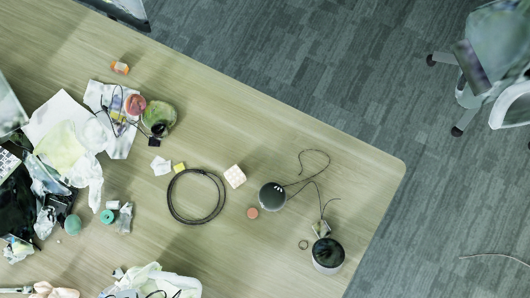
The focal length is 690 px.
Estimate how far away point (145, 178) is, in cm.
250.9
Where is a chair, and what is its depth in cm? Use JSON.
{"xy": [529, 23], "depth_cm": 285.9}
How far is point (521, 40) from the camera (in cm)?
283.8
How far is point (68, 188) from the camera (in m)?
2.481
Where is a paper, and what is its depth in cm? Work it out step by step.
Location: (94, 96)
Endpoints: (93, 111), (102, 84)
Size in the image = sqrt((102 - 93)^2 + (111 - 84)^2) = 28 px
True size ≈ 11.2 cm
Distance = focal length * true size / size in the image = 690 * 11.2 / 28 = 276.0 cm
